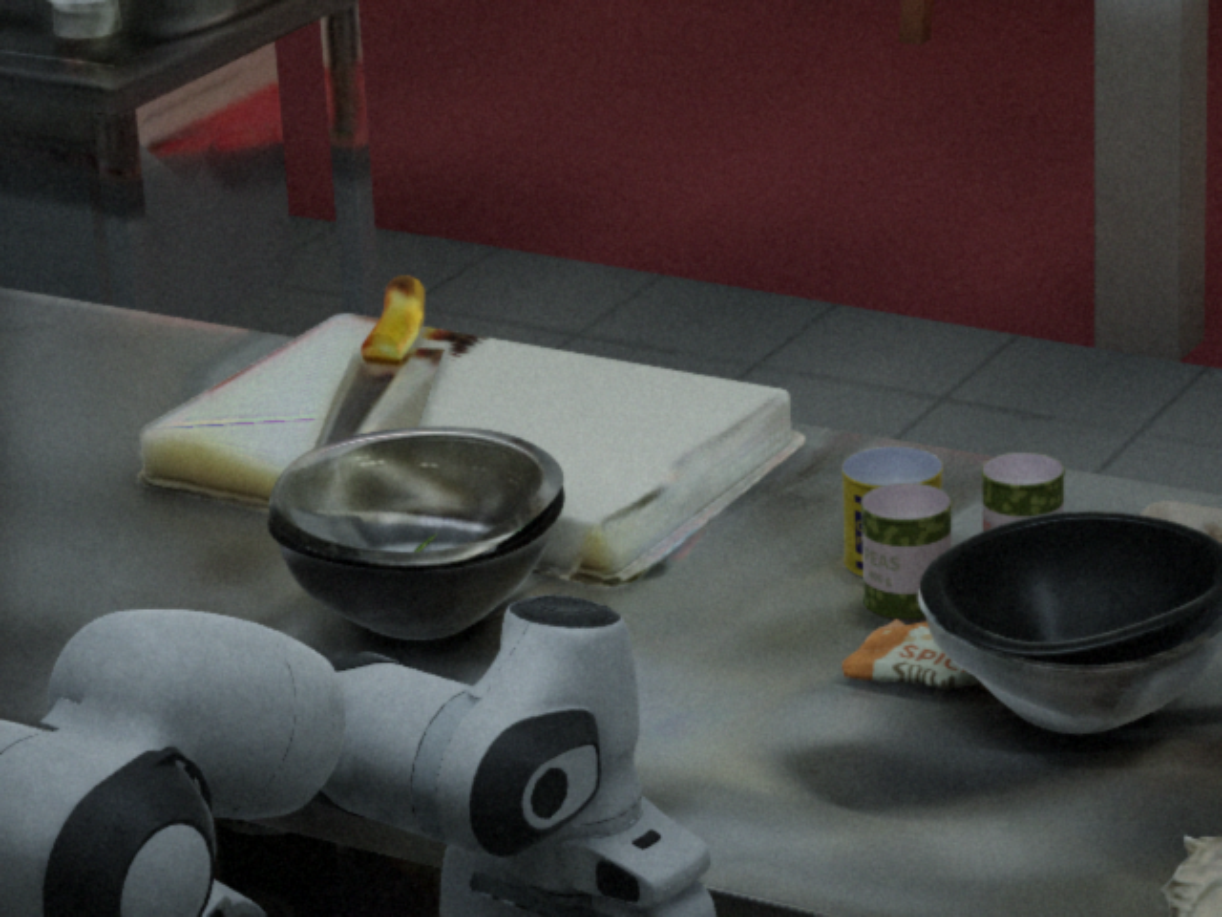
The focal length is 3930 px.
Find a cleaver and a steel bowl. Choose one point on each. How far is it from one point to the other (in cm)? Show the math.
Cleaver: pixel (369, 388), depth: about 331.8 cm
Steel bowl: pixel (422, 488), depth: about 306.4 cm
Offset across the image: about 10.0 cm
Depth offset = 331.8 - 306.4 = 25.4 cm
Distance = sqrt(offset across the image^2 + depth offset^2) = sqrt(10.0^2 + 25.4^2) = 27.3 cm
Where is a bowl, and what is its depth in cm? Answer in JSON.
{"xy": [1102, 705], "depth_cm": 272.7}
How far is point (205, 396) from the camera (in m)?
3.334
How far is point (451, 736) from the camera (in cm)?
235.2
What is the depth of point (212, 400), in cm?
332.5
